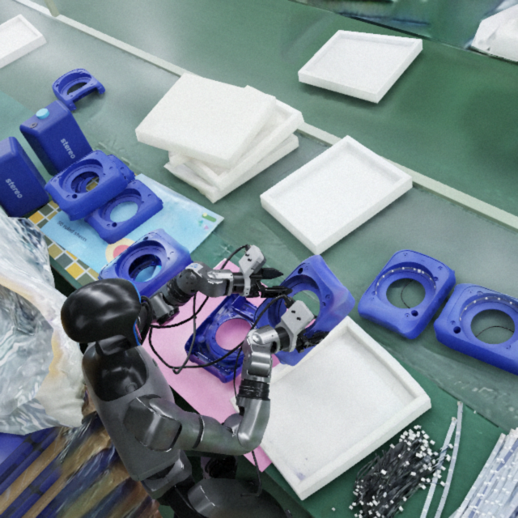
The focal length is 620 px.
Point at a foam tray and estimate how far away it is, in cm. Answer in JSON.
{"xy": [350, 175], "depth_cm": 185.7}
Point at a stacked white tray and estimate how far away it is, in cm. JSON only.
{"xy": [193, 129], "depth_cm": 191.3}
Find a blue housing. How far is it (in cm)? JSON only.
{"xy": [308, 275], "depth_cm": 141.2}
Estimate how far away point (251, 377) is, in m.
1.220
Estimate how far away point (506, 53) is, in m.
2.078
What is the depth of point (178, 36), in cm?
272.7
